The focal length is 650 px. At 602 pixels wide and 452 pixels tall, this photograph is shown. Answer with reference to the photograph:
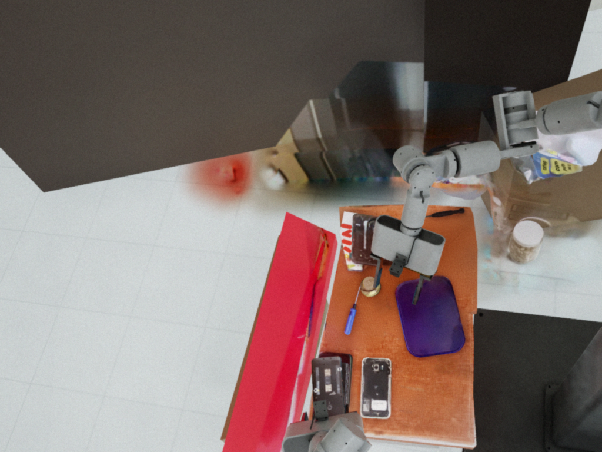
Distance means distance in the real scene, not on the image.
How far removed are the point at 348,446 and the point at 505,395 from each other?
2.662ft

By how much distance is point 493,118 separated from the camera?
203.0 cm

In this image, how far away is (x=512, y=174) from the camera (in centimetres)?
195.1

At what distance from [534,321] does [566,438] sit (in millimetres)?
358

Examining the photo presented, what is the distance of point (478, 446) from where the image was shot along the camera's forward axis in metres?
1.70

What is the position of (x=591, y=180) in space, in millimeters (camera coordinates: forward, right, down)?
(2018, 904, -142)

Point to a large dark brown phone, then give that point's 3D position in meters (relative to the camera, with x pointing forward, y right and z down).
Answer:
(362, 236), at (1.714, 0.162, 0.029)

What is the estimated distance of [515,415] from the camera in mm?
1719

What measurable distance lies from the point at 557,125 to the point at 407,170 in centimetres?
31.6

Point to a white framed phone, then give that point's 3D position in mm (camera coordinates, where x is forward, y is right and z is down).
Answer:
(374, 390), at (1527, 172, 387)

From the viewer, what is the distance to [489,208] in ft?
7.56

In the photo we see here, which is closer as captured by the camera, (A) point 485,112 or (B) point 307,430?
(B) point 307,430

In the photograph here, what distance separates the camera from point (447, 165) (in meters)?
1.42

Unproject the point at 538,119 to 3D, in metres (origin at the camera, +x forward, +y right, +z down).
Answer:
(1.375, 0.503, -0.226)

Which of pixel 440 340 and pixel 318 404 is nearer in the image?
pixel 318 404

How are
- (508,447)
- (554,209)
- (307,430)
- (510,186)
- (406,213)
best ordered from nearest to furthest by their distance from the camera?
1. (307,430)
2. (406,213)
3. (508,447)
4. (510,186)
5. (554,209)

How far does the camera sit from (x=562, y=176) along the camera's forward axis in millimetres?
1985

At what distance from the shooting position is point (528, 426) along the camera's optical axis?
1.70 meters

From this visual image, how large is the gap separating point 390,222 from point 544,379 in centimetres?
67.1
